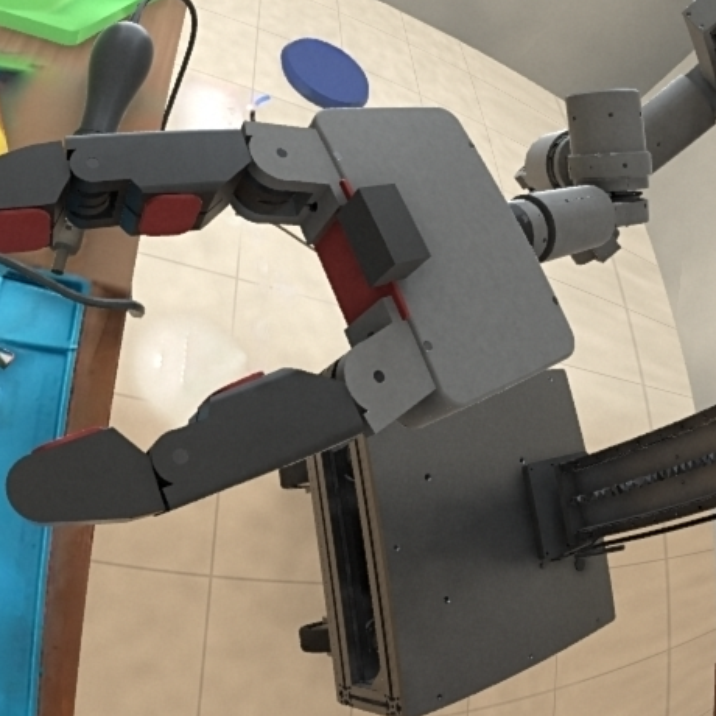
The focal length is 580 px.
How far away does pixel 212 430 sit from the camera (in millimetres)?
214

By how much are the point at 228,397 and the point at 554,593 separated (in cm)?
90.7

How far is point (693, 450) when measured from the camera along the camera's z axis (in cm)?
78.4

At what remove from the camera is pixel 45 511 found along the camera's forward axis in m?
0.177

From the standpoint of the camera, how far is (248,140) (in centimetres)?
27.5

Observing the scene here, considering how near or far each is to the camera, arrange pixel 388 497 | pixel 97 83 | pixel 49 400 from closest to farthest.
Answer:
pixel 49 400
pixel 97 83
pixel 388 497

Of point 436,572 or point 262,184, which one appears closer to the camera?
point 262,184

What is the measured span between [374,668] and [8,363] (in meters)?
0.790

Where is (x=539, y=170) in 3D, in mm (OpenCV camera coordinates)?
(191, -182, 556)

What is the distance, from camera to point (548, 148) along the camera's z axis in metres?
0.520

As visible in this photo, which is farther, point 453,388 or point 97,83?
point 97,83

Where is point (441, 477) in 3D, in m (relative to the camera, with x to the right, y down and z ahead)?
(0.130, 0.182, 0.881)

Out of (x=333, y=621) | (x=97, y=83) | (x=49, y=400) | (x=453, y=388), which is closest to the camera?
(x=453, y=388)

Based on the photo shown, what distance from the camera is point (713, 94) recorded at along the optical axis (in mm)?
568

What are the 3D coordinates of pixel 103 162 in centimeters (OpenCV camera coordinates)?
(-11.1, -8.5, 22.8)

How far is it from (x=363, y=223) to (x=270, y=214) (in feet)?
0.211

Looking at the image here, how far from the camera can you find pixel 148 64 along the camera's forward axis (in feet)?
1.302

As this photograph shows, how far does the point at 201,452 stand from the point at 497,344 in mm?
161

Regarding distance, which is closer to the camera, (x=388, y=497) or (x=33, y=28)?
(x=33, y=28)

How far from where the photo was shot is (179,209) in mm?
252

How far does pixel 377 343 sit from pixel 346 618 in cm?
73.0

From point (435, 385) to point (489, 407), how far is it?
0.746 meters

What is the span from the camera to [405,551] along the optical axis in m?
0.802
